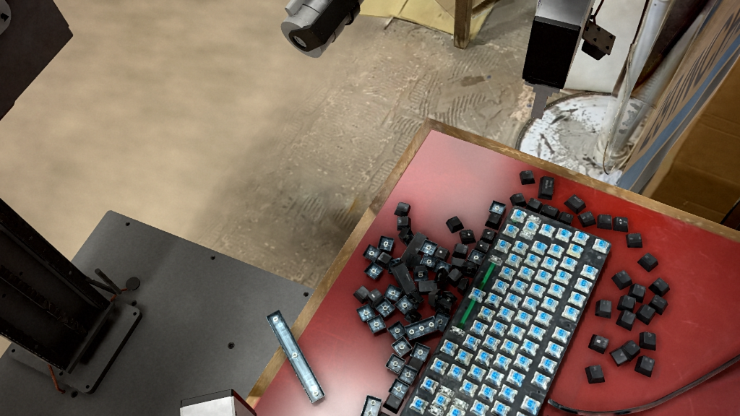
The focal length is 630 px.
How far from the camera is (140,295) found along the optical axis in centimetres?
122.6

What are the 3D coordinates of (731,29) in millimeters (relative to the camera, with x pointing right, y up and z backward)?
(683, 338, -1198)

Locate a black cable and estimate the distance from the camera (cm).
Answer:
(554, 404), 67.0 cm

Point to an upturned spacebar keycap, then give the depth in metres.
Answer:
(279, 323), 0.754 metres

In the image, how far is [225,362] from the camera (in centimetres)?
114.5

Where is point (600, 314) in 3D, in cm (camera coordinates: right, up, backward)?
(26.4, -12.2, -72.9)

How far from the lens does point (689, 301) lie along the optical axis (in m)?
0.733

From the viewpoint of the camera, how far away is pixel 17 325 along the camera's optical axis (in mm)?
1012

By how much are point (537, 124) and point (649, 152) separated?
44.8 centimetres

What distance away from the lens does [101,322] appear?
1145 mm

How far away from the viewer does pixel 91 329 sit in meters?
1.138

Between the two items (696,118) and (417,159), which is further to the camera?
(696,118)

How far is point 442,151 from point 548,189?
0.151 m

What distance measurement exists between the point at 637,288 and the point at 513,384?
19.1cm

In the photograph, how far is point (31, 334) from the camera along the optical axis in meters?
1.048

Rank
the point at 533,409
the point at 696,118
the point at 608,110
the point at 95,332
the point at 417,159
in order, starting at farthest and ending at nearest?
1. the point at 608,110
2. the point at 95,332
3. the point at 696,118
4. the point at 417,159
5. the point at 533,409

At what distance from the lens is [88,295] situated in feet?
3.591

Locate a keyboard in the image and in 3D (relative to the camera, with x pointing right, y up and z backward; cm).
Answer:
[504, 339], at (15.0, -14.7, -70.8)

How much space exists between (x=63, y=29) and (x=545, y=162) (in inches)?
23.15

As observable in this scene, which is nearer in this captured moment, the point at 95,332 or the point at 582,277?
the point at 582,277
